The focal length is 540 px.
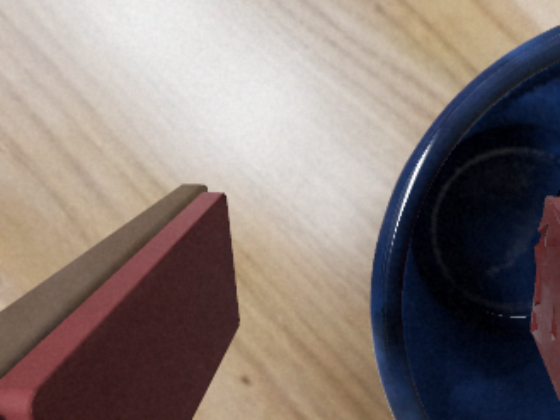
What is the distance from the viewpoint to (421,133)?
0.171 meters

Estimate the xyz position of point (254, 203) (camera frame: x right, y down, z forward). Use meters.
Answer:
(-0.006, -0.002, 0.185)

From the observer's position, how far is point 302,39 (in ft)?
0.583

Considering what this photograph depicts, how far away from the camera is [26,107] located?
0.653 ft

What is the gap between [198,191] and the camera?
0.076 meters

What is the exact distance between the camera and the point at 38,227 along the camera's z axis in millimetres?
201

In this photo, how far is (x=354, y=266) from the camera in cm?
17.9

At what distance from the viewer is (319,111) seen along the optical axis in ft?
0.584

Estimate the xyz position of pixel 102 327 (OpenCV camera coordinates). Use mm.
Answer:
(-13, 9, 47)

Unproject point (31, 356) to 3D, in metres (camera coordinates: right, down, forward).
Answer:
(-0.017, 0.010, 0.043)

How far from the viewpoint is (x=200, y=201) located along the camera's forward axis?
2.89 inches

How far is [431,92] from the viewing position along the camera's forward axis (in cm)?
16.9
